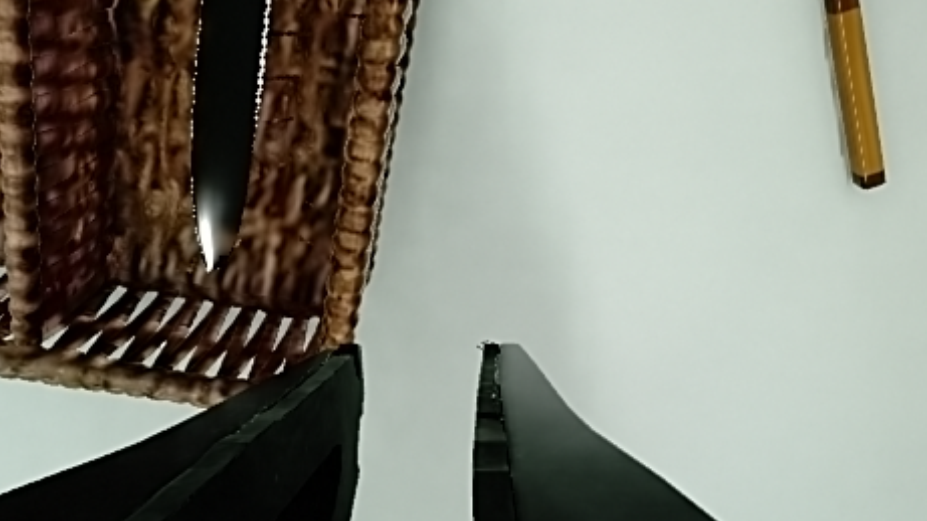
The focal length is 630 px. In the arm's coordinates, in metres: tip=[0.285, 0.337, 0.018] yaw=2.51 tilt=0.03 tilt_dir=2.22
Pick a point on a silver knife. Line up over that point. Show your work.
Silver knife: at (232, 67)
Going straight down, the gripper lands at: (459, 148)
Gap right in the image ≈ -0.063 m
Gap up in the image ≈ 0.027 m
Image right, in the arm's axes = (cos(yaw), sin(yaw)) = (cos(2.51), sin(2.51)) = (-0.807, 0.590)
Image up, in the arm's axes = (-sin(yaw), cos(yaw)) = (-0.590, -0.807)
Move = gap right * image right + gap up * image up = -0.063 * (-0.807, 0.590) + 0.027 * (-0.590, -0.807) = (0.035, -0.059) m
Goal = tip + move = (0.285, 0.337) + (0.035, -0.059) = (0.320, 0.278) m
Length of the move = sqrt(0.035^2 + (-0.059)^2) = 0.069 m
Lined up already (within 0.02 m)? 0.069 >= 0.02, so no
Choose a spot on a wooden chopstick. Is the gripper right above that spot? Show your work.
Wooden chopstick: at (857, 93)
Going straight down, the gripper lands at: (459, 148)
Gap right in the image ≈ 0.117 m
Gap up in the image ≈ 0.018 m
Image right, in the arm's axes = (cos(yaw), sin(yaw)) = (cos(2.51), sin(2.51)) = (-0.807, 0.590)
Image up, in the arm's axes = (-sin(yaw), cos(yaw)) = (-0.590, -0.807)
Move = gap right * image right + gap up * image up = 0.117 * (-0.807, 0.590) + 0.018 * (-0.590, -0.807) = (-0.105, 0.055) m
Goal = tip + move = (0.285, 0.337) + (-0.105, 0.055) = (0.180, 0.392) m
Length of the move = sqrt((-0.105)^2 + 0.055^2) = 0.119 m
Lined up (within 0.02 m)? 0.119 >= 0.02, so no
